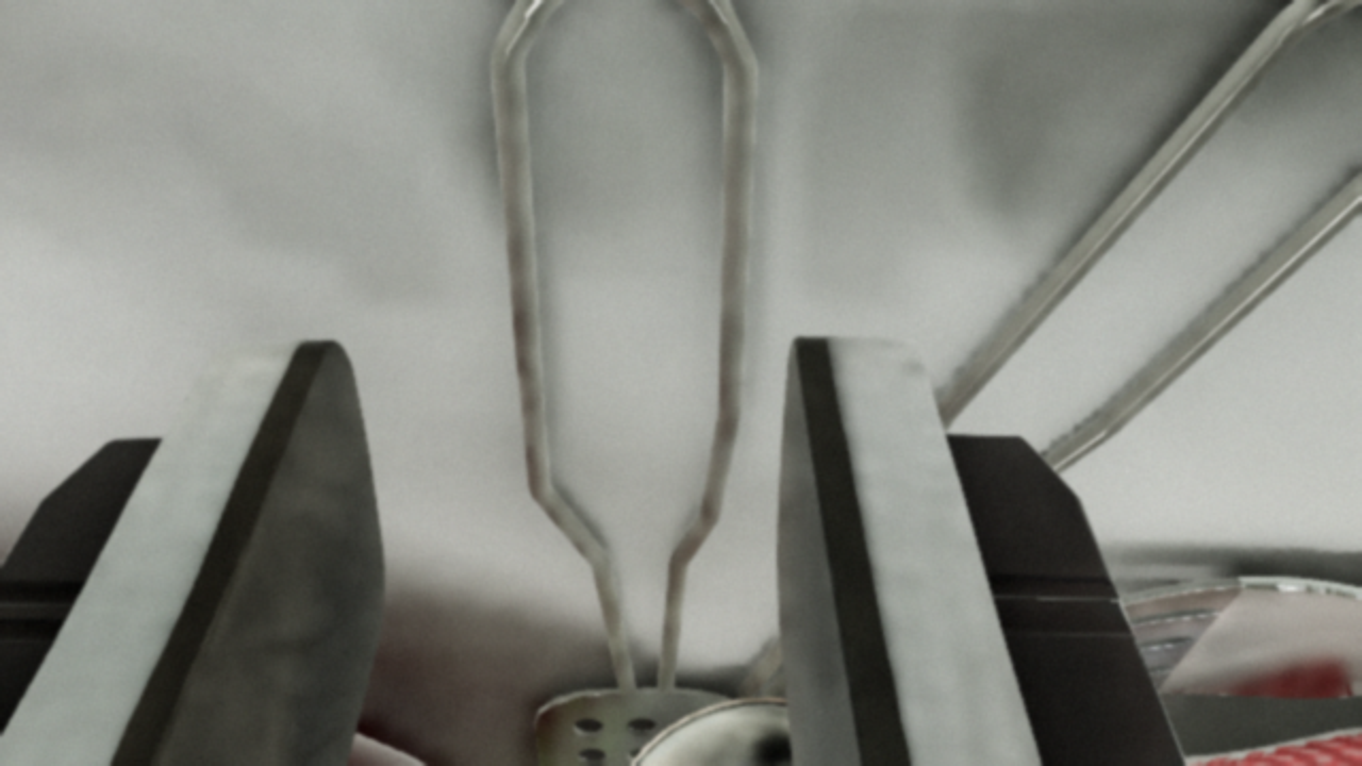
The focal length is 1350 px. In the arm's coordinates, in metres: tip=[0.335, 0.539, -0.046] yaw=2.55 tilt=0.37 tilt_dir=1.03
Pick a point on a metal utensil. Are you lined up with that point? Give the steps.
Metal utensil: pixel (1084, 252)
Spot straight below the gripper: (583, 234)
Error right in the picture: about 0.033 m
Error up in the picture: about 0.001 m
Picture right, in the arm's axes = (cos(yaw), sin(yaw)) = (cos(2.55), sin(2.55)) = (-0.830, 0.558)
Picture up, in the arm's axes = (-sin(yaw), cos(yaw)) = (-0.558, -0.830)
Move = error right * picture right + error up * picture up = 0.033 * (-0.830, 0.558) + 0.001 * (-0.558, -0.830) = (-0.028, 0.018) m
Goal = tip + move = (0.335, 0.539) + (-0.028, 0.018) = (0.307, 0.557) m
Length of the move = sqrt((-0.028)^2 + 0.018^2) = 0.033 m
Lined up (within 0.02 m)? 0.033 >= 0.02, so no
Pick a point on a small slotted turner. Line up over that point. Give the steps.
Small slotted turner: pixel (735, 43)
Spot straight below the gripper: (583, 234)
Error right in the picture: about 0.010 m
Error up in the picture: about 0.020 m
Picture right, in the arm's axes = (cos(yaw), sin(yaw)) = (cos(2.55), sin(2.55)) = (-0.830, 0.558)
Picture up, in the arm's axes = (-sin(yaw), cos(yaw)) = (-0.558, -0.830)
Move = error right * picture right + error up * picture up = 0.010 * (-0.830, 0.558) + 0.020 * (-0.558, -0.830) = (-0.019, -0.011) m
Goal = tip + move = (0.335, 0.539) + (-0.019, -0.011) = (0.316, 0.528) m
Length of the move = sqrt((-0.019)^2 + (-0.011)^2) = 0.022 m
Lined up before moving (within 0.02 m)? 0.022 >= 0.02, so no
